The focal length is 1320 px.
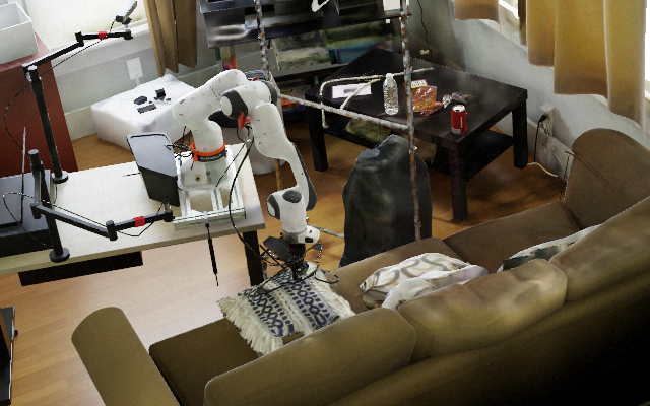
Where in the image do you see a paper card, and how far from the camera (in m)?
(339, 91), 6.329 m

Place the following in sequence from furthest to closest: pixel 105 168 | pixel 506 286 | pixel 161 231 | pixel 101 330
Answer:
pixel 105 168 → pixel 161 231 → pixel 101 330 → pixel 506 286

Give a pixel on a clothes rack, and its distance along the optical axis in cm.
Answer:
(405,57), 500.1 cm

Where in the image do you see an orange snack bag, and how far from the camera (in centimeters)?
(429,93), 606.3 centimeters

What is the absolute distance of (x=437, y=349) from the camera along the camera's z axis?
13.948 feet

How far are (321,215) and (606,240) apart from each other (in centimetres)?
203.7

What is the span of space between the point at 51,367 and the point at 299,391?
6.105 feet

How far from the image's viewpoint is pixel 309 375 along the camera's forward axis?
404.8cm

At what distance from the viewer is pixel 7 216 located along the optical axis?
4987mm

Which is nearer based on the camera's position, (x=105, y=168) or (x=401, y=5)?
(x=401, y=5)

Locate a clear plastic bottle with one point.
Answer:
(390,88)

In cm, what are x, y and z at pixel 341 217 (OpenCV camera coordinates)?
(7.9, 6.9, 622.4)

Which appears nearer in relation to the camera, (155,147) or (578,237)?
(578,237)

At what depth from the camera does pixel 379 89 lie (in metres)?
6.32

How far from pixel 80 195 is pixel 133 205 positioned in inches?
9.84

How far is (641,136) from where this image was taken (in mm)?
5610

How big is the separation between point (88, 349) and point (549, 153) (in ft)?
8.81

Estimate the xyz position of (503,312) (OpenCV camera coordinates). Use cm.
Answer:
(57.4, 35.1, 424.6)

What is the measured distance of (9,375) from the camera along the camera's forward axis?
5.34 meters

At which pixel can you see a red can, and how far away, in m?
[458,123], 5.867 m

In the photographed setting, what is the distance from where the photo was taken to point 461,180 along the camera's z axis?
5.98 m

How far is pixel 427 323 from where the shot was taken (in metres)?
4.22
